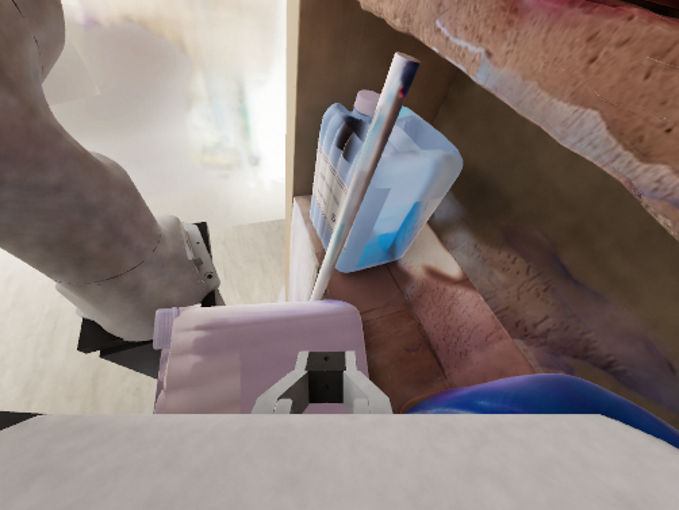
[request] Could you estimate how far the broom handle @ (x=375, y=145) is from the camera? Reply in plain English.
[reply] Depth: 22.8cm.
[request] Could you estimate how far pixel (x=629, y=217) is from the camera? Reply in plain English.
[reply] Depth: 29.8cm.
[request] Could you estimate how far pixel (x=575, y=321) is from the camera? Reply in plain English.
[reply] Depth: 36.8cm.
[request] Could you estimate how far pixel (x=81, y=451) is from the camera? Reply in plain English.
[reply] Depth: 6.4cm.
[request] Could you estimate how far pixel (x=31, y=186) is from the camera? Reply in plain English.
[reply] Depth: 14.4cm.
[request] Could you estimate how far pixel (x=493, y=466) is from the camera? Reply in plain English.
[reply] Depth: 6.0cm.
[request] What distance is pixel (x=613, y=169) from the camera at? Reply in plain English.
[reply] Maybe 8.0cm.
